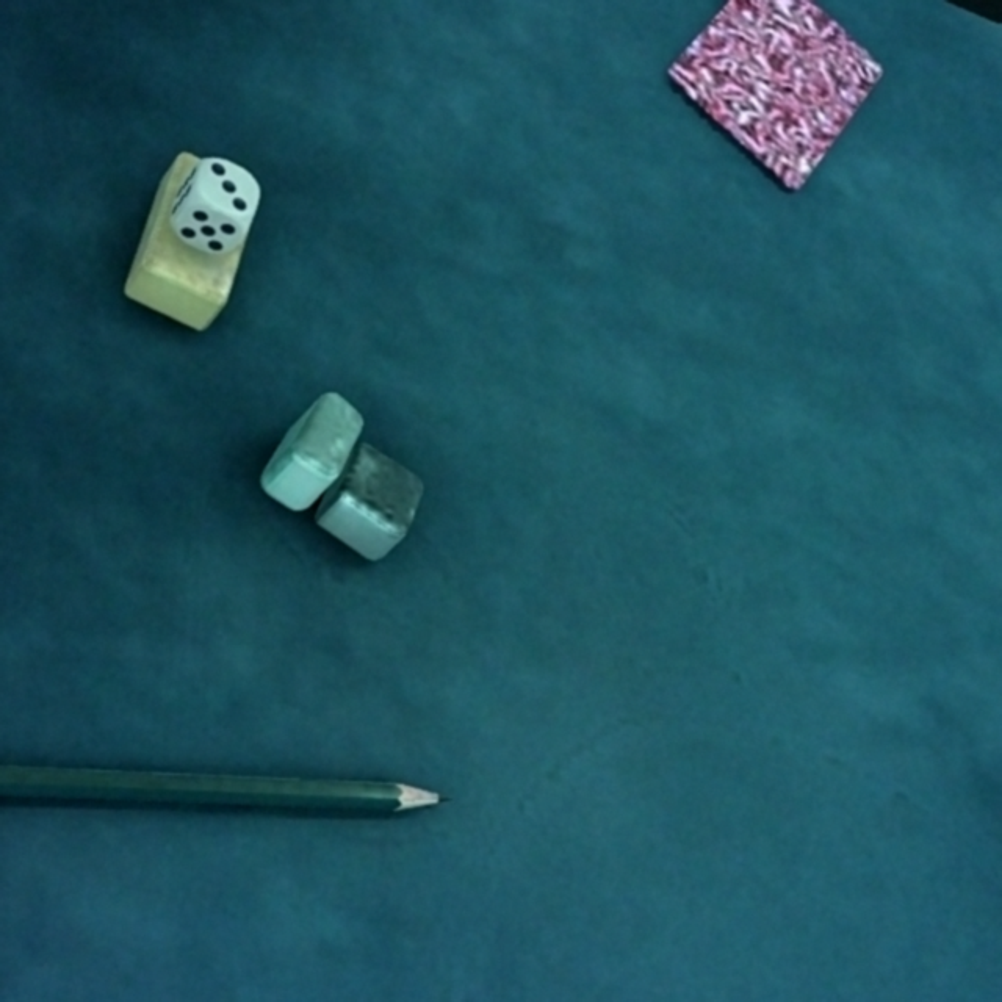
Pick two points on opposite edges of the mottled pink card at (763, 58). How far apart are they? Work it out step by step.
Real size ≈ 5.6 cm
Opposite edges: (717, 16), (840, 130)
Size in pixels = √((840 - 717)² + (130 - 16)²) = 168 px
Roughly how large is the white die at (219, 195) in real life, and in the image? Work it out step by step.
Real size ≈ 2.4 cm
Opposite edges: (194, 247), (235, 164)
Size in pixels = √((235 - 194)² + (247 - 164)²) = 93 px
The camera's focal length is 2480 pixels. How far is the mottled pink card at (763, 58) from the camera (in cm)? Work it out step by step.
Depth = focal length · real size / size in pixels = 2480 · 5.6 / 168 = 82.7 cm
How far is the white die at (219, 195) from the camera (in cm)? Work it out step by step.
Depth = focal length · real size / size in pixels = 2480 · 2.4 / 93 = 64.0 cm
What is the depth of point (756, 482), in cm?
72.9
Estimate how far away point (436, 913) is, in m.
0.60
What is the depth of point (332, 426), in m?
0.63
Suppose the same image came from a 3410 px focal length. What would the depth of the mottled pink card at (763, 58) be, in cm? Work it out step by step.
Depth = focal length · real size / size in pixels = 3410 · 5.6 / 168 = 113.7 cm
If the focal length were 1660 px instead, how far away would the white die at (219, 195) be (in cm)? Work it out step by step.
Depth = focal length · real size / size in pixels = 1660 · 2.4 / 93 = 42.8 cm
